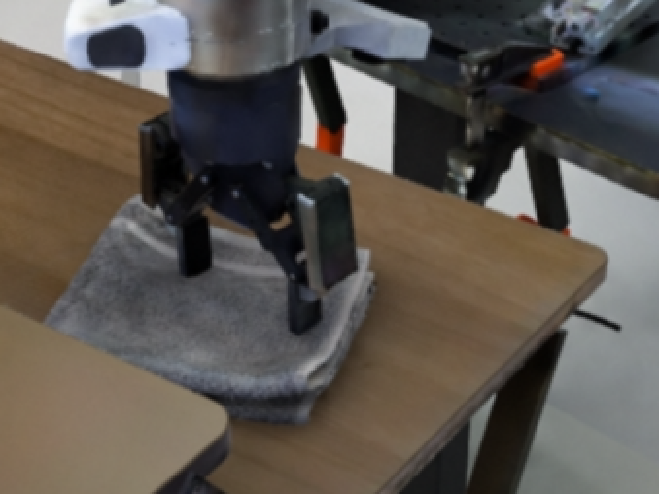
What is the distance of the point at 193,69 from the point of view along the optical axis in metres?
0.81

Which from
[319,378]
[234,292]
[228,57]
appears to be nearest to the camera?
[228,57]

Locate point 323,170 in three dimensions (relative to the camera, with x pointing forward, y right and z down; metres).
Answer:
(1.106, -0.004, -0.055)

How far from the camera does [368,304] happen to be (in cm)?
95.9

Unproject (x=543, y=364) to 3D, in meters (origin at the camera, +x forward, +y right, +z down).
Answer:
(0.978, 0.139, 0.076)

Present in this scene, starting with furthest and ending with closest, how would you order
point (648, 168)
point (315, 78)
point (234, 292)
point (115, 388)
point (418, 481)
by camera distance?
point (418, 481) > point (315, 78) > point (648, 168) > point (234, 292) > point (115, 388)

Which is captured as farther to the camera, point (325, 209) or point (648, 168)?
point (648, 168)

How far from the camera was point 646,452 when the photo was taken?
1.92m

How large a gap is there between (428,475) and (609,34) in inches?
20.93

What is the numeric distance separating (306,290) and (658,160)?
0.35m

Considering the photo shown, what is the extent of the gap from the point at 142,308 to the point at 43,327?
0.667 ft

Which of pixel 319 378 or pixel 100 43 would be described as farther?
pixel 319 378

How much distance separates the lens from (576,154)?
44.67 inches

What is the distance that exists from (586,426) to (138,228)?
110.7 centimetres

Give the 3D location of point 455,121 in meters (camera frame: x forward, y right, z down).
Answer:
(1.325, 0.110, -0.109)

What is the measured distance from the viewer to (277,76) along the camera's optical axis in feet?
2.73

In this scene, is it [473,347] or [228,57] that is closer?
[228,57]

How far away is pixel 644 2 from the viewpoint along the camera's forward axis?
4.223 feet

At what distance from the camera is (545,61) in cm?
119.2

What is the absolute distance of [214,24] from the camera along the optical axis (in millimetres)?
789

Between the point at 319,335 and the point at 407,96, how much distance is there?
495 mm

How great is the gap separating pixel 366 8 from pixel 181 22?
0.13 metres

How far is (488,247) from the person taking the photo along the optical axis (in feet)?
3.34
